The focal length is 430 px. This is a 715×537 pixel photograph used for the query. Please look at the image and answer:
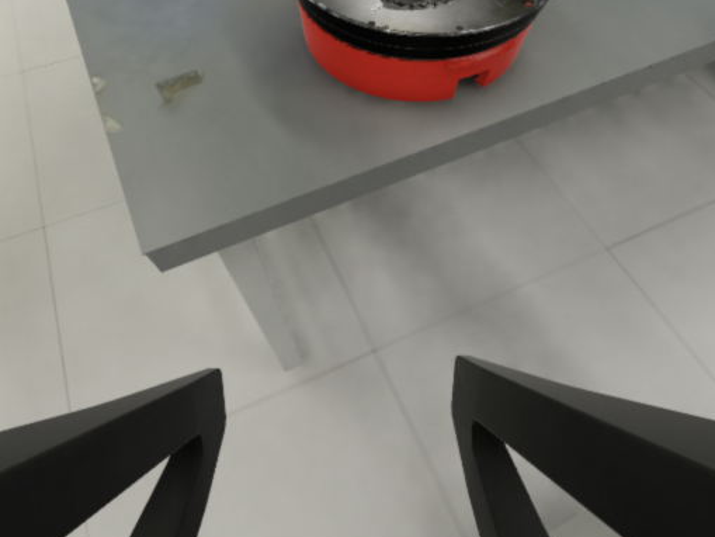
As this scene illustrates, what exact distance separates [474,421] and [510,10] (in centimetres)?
40.6

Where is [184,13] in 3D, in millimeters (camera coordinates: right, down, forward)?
(-179, -263, 441)

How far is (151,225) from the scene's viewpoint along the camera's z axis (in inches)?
12.79

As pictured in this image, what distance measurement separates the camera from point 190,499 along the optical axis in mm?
74

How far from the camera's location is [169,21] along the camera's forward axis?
43.4 cm

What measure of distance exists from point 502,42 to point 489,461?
0.358m

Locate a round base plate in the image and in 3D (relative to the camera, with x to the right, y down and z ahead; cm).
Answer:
(403, 51), at (3.5, -16.8, 33.5)

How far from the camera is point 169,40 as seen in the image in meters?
0.422

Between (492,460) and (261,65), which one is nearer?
(492,460)

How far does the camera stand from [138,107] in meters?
0.380

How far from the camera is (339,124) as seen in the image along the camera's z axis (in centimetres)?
37.4

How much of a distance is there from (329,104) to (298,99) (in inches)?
1.14

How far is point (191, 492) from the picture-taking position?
75mm

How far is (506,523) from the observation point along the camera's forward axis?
0.069 meters

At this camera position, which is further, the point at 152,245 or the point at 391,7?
the point at 391,7

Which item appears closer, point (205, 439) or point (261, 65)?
point (205, 439)

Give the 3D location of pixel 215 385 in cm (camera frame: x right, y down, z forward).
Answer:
(-2.9, 2.4, 8.7)

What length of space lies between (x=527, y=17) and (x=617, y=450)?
0.380 meters
